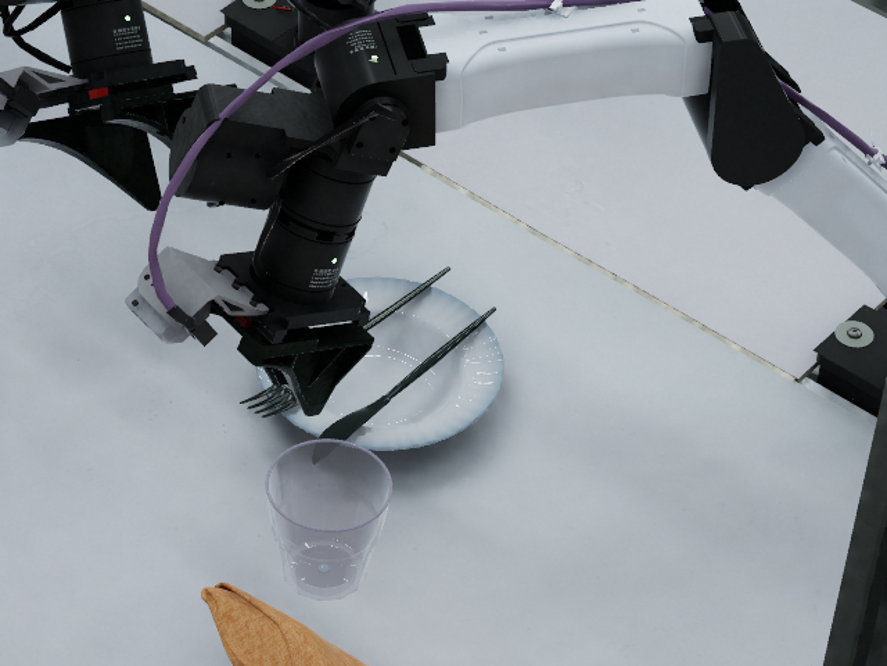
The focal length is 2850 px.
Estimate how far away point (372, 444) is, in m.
2.015
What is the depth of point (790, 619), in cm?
196.4
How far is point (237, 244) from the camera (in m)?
2.217
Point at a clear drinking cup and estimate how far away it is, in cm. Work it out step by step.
Location: (338, 541)
Opposite edges: (322, 438), (344, 596)
Size in the image = √((344 − 322)² + (596 − 438)²) = 160 px
True size ≈ 10.9 cm
Distance = focal length × true size / size in the image = 2850 × 10.9 / 160 = 194.2 cm
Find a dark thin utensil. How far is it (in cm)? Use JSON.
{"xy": [377, 318], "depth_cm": 209.7}
